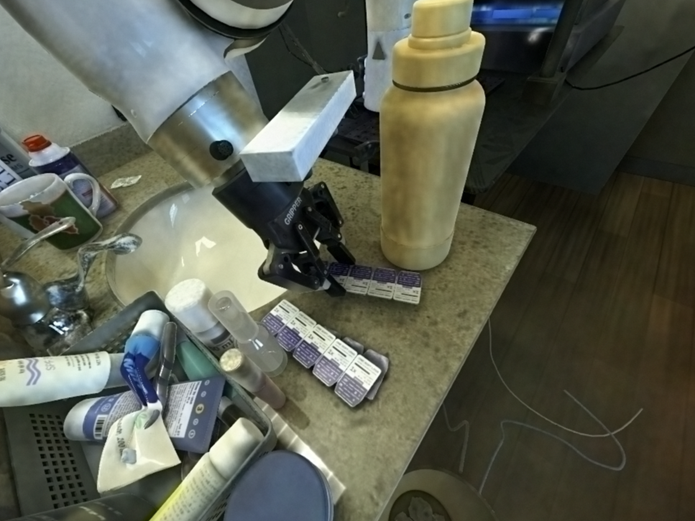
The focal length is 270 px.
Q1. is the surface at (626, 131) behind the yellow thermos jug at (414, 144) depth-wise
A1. yes

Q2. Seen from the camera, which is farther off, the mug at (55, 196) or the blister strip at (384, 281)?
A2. mug

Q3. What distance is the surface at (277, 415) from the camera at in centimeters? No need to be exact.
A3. 26

